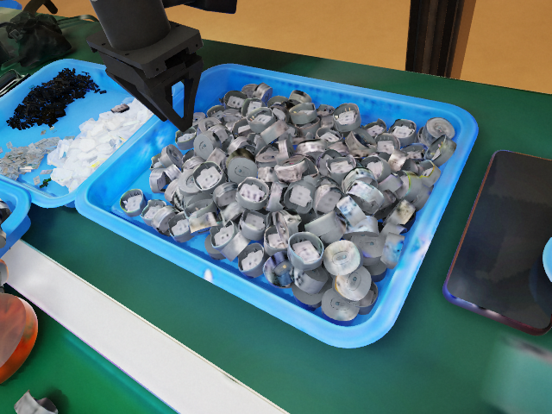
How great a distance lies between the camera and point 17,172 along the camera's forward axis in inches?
18.71

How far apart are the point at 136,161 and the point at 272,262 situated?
0.739 ft

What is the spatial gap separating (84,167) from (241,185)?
0.704ft

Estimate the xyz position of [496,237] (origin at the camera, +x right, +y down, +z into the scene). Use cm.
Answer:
(17.2, 2.4, 30.2)

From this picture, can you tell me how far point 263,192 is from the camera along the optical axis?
34.0 centimetres

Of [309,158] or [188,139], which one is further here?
[188,139]

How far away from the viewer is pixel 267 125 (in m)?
0.39

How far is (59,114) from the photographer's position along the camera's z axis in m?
0.55

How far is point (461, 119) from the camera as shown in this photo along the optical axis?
0.36 m

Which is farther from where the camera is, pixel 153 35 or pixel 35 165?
pixel 35 165

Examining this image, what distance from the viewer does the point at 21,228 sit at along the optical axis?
0.41m

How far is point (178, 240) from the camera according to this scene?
358mm

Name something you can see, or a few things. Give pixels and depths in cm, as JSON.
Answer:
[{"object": "housing", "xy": [310, 257], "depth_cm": 28.6}]

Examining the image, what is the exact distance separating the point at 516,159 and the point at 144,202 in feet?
1.16

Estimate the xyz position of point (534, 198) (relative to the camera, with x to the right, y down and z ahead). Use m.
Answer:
(0.211, -0.007, 0.317)

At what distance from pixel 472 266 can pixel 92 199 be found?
1.160 feet

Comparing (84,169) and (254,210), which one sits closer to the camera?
(254,210)

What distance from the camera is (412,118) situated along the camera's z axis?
392 mm
